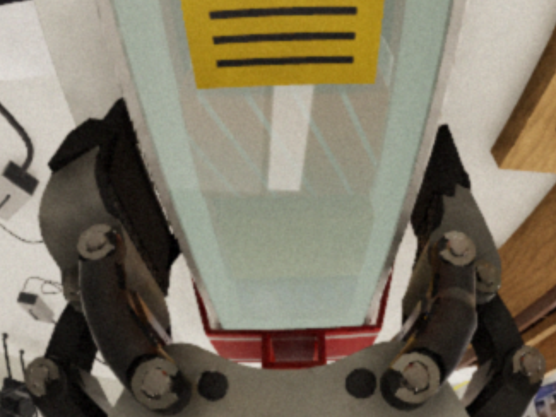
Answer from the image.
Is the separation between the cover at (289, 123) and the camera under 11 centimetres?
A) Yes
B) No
A
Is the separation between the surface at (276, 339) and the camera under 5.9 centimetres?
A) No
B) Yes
A
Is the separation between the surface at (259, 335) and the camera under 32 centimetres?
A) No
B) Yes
B
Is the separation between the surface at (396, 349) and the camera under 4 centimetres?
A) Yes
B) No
B
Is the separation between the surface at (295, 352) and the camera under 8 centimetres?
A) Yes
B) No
B
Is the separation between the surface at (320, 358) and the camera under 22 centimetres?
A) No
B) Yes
B
